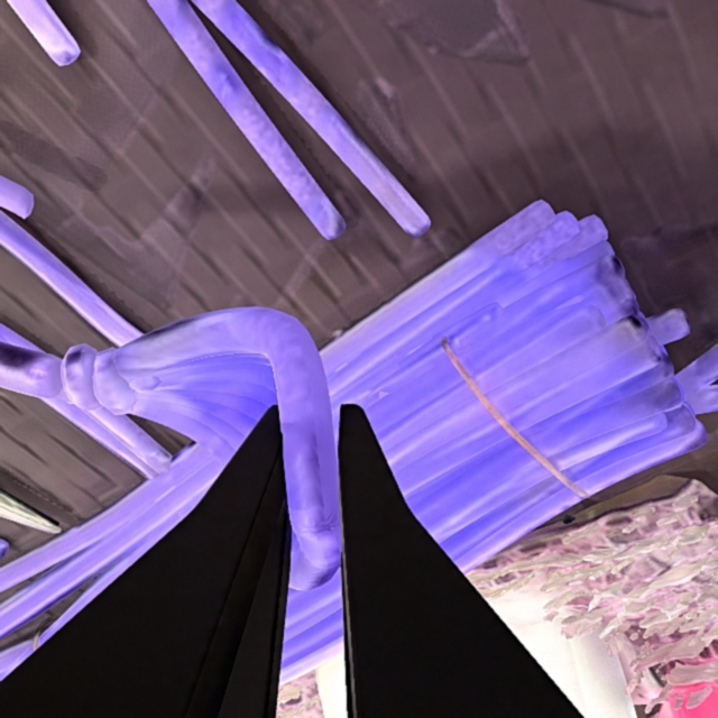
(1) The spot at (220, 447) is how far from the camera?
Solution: 0.142 m.
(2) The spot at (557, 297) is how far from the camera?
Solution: 0.200 m.
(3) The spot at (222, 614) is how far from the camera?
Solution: 0.073 m.
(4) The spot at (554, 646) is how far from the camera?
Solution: 0.288 m.
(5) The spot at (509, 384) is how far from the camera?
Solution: 0.200 m.
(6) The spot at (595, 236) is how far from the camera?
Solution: 0.197 m.
